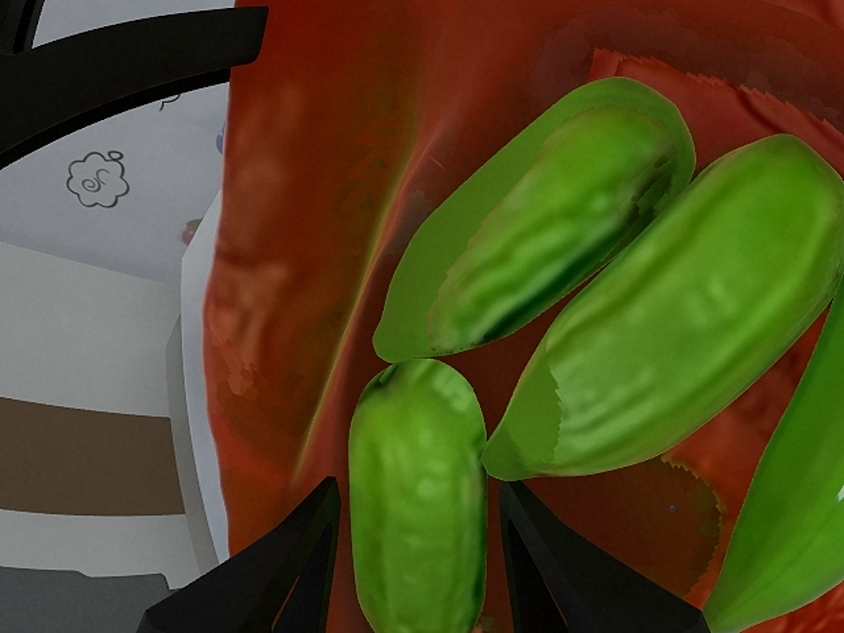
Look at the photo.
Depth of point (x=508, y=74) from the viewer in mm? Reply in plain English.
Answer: Measured from the camera, point (x=508, y=74) is 107 mm away.
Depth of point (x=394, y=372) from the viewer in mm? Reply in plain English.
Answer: Measured from the camera, point (x=394, y=372) is 114 mm away.
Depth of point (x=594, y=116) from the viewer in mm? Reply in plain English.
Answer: Measured from the camera, point (x=594, y=116) is 76 mm away.
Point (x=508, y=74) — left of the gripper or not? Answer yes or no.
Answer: No
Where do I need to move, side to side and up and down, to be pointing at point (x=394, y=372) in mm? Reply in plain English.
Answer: The planar move that aligns the end effector with point (x=394, y=372) is 7 mm to the left and 34 mm up.
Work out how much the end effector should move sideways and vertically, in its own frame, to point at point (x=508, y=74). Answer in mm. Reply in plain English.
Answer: In gripper coordinates, pointing the fingers straight at point (x=508, y=74) calls for a shift of 31 mm to the right and 130 mm up.
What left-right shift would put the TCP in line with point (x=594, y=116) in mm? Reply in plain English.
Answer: The lateral offset of point (x=594, y=116) from the gripper fingertips is 44 mm to the right.
